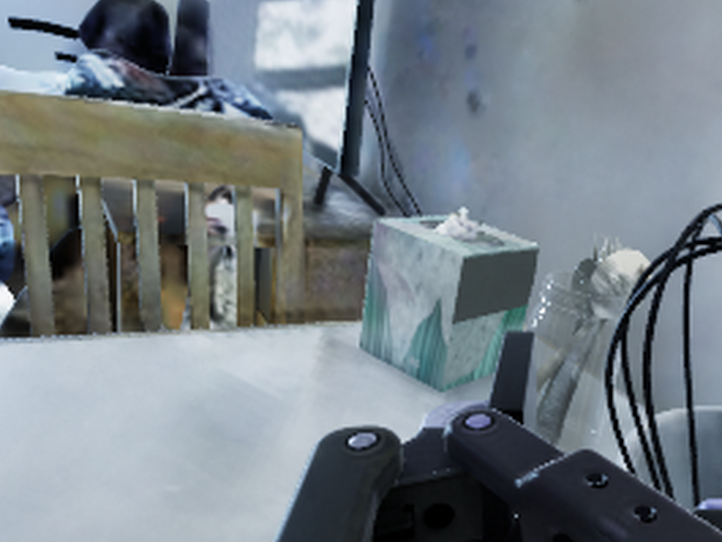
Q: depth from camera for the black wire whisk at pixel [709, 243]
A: The depth is 15.4 centimeters.
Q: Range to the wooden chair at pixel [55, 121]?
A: 99.4 centimeters, roughly.
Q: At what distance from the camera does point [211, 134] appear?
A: Maybe 107.8 centimeters.
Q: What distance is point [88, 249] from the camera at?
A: Estimated at 102.8 centimeters.
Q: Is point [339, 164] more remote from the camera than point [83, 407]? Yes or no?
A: yes
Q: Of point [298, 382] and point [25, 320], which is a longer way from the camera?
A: Point [25, 320] is farther.
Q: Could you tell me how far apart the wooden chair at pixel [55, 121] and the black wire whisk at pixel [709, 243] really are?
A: It comes to 95.8 centimeters.
